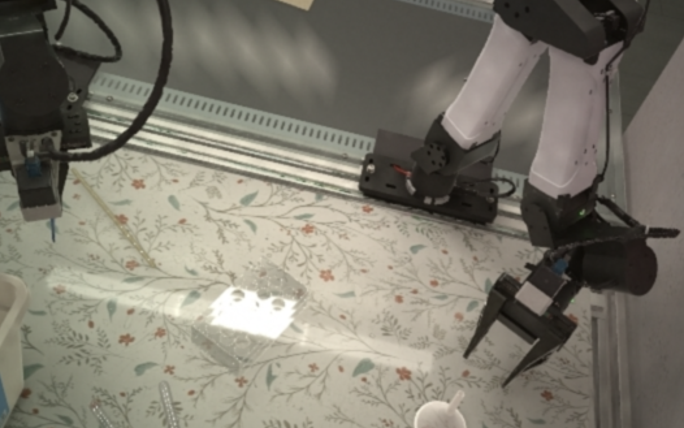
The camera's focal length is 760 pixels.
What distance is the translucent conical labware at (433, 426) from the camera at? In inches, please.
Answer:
The camera is 33.7 inches from the translucent conical labware at (433, 426).
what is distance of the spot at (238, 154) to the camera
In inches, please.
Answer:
Roughly 43.1 inches from the viewpoint.
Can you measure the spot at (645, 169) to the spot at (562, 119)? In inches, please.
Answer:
About 16.5 inches.
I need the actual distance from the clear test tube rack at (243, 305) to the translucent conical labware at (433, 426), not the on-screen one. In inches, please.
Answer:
Approximately 10.2 inches.
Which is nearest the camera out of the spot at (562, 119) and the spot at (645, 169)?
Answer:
The spot at (562, 119) is nearer.
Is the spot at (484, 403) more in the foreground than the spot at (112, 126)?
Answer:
yes
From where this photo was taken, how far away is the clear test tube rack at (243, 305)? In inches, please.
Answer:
The clear test tube rack at (243, 305) sits about 35.2 inches away.
